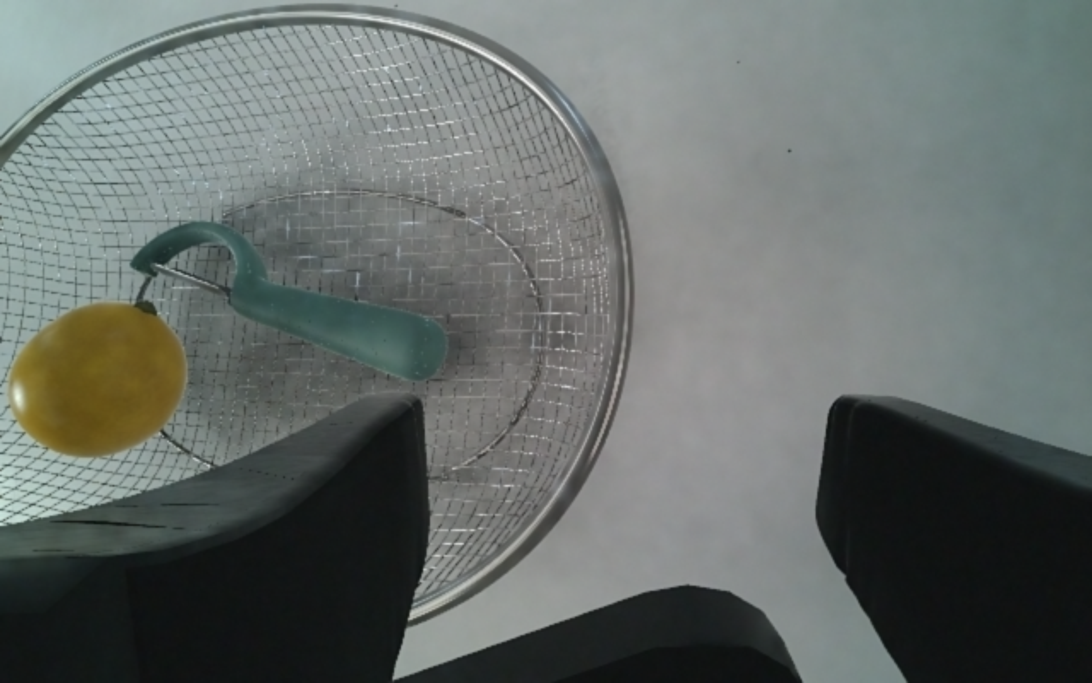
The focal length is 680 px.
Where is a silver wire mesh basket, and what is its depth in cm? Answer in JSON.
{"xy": [623, 256], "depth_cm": 18.0}
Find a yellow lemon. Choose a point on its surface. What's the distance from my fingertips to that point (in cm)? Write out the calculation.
Where the fingertips would meet: pixel (625, 448), depth ≈ 10.0 cm
Yellow lemon: pixel (79, 376), depth ≈ 25.3 cm
Ahead = object depth − fingertip depth = 25.3 − 10.0 = 15.3 cm
Right of the fingertips ≈ -18.5 cm
Down from the fingertips ≈ -0.3 cm
Total distance = √(ahead² + right² + down²) = √(15.3² + (-18.5)² + (-0.3)²) = 24.0 cm
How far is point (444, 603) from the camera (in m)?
0.184
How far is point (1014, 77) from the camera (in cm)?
21.4
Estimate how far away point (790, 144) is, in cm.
23.6
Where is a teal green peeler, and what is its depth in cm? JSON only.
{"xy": [413, 357], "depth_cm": 24.1}
